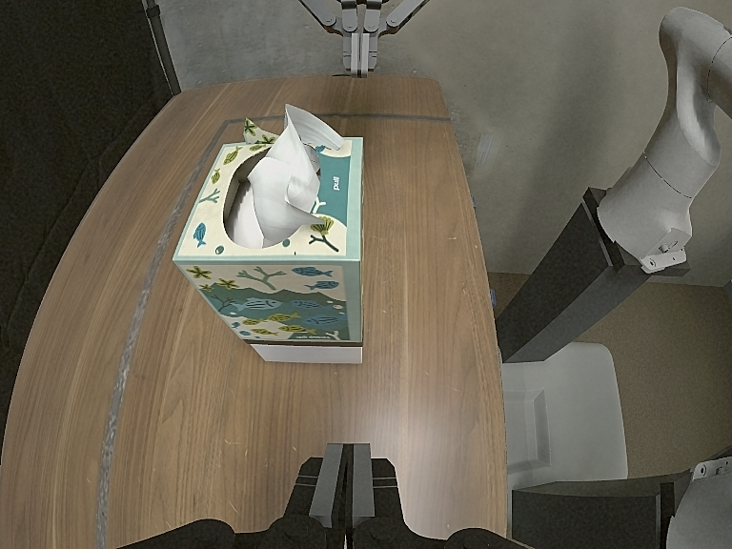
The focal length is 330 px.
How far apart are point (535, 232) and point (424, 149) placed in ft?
2.874

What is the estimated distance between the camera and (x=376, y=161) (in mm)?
534

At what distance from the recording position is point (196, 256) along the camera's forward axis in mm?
169

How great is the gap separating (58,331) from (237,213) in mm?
430

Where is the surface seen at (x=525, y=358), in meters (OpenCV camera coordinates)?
(0.447, 0.236, 0.823)

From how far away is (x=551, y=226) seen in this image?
1.169 meters

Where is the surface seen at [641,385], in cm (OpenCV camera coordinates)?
(134.1, 54.0, 113.0)

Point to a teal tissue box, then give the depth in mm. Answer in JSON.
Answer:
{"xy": [302, 288], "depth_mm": 198}

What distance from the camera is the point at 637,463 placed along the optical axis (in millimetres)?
934

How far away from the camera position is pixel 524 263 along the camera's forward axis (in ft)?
4.564

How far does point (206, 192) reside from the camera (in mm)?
198

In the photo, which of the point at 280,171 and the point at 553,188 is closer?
the point at 280,171

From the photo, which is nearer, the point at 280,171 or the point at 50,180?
the point at 280,171

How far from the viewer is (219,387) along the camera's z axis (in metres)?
0.331

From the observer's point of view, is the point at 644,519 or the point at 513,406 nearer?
the point at 644,519

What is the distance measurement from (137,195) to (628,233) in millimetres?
855

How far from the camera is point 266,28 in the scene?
624 millimetres

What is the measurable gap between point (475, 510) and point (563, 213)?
3.839 ft
